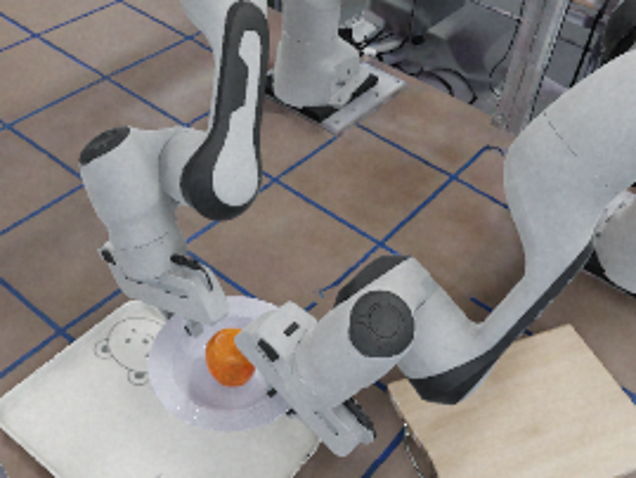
Of pixel (634, 296) and the wooden cutting board located at (580, 441), which sits deeper in the scene?
=> pixel (634, 296)
What depth would a depth sensor at the camera report for pixel (325, 53) in millimetres?
=> 1407
From pixel (218, 65), how far is the wooden cutting board located at (580, 441) in millimetres?
=> 699
Tell me how far into the scene pixel (424, 363) sits, measured from the camera. Answer in millimetres.
=> 768
As seen in the photo, which lies farther from the camera: pixel (48, 202) or pixel (256, 178)?
=> pixel (48, 202)
